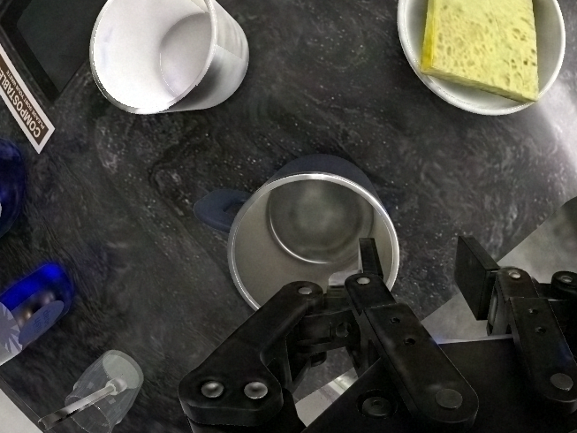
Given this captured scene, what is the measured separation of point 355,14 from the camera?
246mm

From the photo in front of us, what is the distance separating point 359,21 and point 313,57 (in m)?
0.043

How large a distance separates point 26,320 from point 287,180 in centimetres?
26.6

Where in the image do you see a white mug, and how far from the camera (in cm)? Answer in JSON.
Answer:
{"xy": [175, 54], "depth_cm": 26.4}

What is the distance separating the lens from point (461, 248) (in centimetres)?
14.8

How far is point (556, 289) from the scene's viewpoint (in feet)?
0.325

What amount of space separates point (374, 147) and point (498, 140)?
0.099 m

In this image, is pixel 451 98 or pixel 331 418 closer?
pixel 331 418

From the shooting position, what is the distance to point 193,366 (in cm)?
34.6

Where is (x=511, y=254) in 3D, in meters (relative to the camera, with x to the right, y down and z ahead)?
(0.280, 0.050, 0.423)

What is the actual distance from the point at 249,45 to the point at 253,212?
5.05 inches

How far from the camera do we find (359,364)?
10.5 centimetres

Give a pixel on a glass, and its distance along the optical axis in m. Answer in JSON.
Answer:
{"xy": [105, 379], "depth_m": 0.308}

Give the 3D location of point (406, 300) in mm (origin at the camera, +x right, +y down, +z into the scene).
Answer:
(97, 70, 300)

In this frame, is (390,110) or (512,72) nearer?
(512,72)

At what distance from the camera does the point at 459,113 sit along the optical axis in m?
0.255

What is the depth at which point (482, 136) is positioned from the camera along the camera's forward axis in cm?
25.7

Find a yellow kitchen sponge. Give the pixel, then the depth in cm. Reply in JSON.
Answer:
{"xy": [485, 18], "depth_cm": 18.9}

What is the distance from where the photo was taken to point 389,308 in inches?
3.60

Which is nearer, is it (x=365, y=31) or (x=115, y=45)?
(x=115, y=45)
